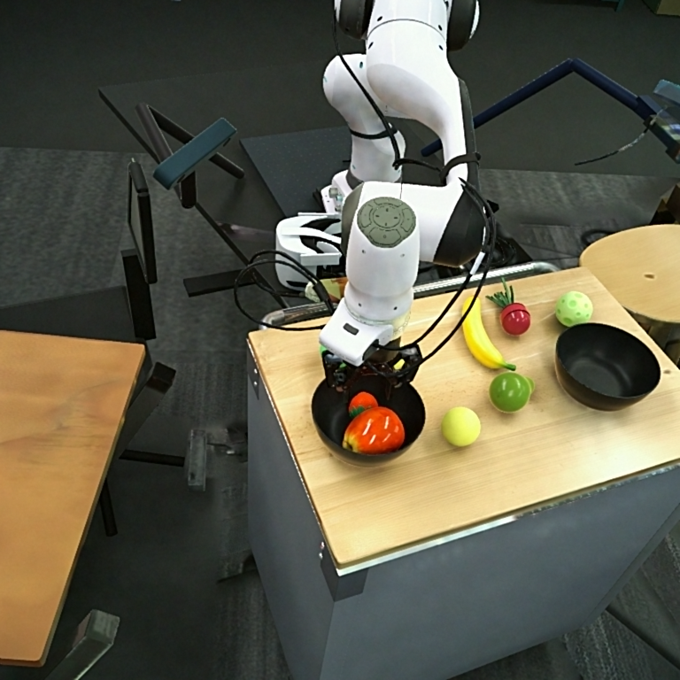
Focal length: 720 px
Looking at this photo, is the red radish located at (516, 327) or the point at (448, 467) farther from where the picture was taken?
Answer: red radish located at (516, 327)
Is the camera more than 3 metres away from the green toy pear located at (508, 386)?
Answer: no
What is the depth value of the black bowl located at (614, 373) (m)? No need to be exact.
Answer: 1.2
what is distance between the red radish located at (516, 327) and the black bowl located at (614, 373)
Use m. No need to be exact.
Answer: 0.2
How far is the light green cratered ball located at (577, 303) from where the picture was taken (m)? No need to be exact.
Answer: 1.3
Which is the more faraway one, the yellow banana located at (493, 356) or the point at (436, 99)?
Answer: yellow banana located at (493, 356)
